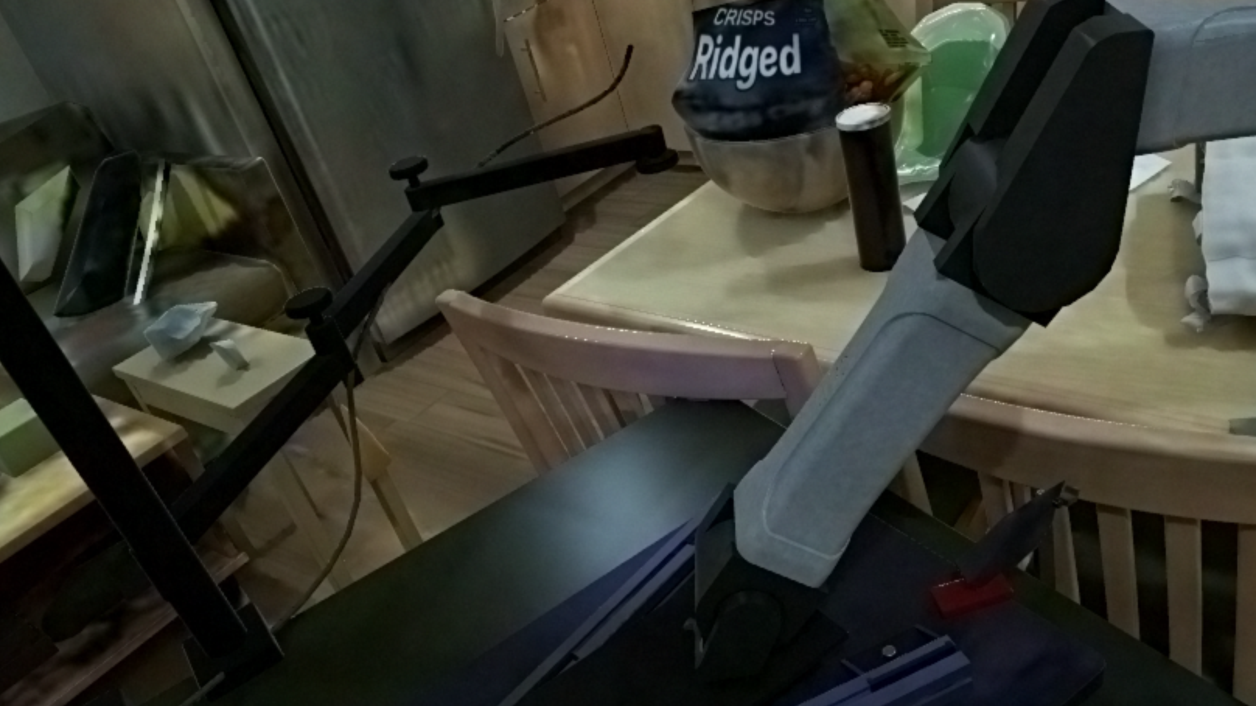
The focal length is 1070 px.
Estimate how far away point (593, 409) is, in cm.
106.6
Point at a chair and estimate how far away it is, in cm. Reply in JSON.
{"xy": [572, 353], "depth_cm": 99.1}
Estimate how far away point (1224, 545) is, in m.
1.170
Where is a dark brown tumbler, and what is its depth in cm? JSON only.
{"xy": [868, 215], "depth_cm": 113.5}
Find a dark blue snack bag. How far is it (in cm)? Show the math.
Pixel: (748, 92)
Edges: (737, 0), (770, 139)
Size in the image = √((770 - 737)² + (139 - 0)²) = 143 px
Actual size ≈ 15.4 cm
Distance from the camera = focal length × actual size / size in the image = 1070 × 15.4 / 143 = 115.2 cm
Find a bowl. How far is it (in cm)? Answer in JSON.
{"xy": [793, 170], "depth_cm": 123.4}
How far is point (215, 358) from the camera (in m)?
1.984
